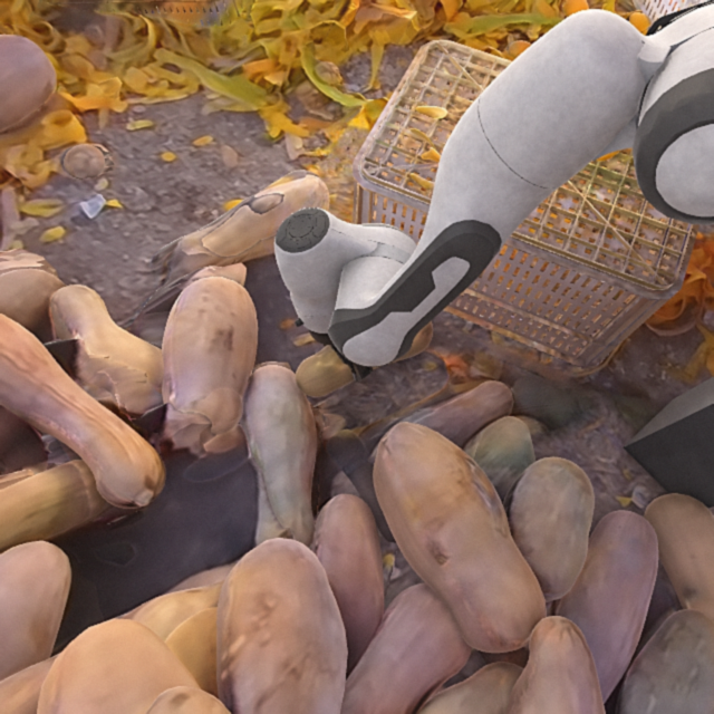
Tell me the distance between the loose squash at pixel column 103, row 441 and the long neck squash at pixel column 268, row 393. Answer: About 10.0 inches
Tell me the distance between the surface at column 579, row 356 and the surface at column 80, row 310. Answer: About 34.9 inches
Tell me the distance between the surface at column 621, row 275 and the blemished tan squash at pixel column 427, row 509. Answer: About 16.7 inches
Tell me the distance between the surface at column 47, row 338 and the surface at column 78, row 63. Answer: About 28.7 inches
Tell me the distance between the surface at column 357, row 351 and the surface at column 422, row 589. Answer: About 14.5 inches
In this picture, how far from the camera is the blemished tan squash at pixel column 427, row 509? Answer: About 28.4 inches
What's the distance from my viewpoint to the loose squash at pixel column 103, row 441? Answer: About 32.3 inches
Need the closer of the surface at column 621, row 275 and the long neck squash at pixel column 268, row 393 to the camera. Answer: The surface at column 621, row 275
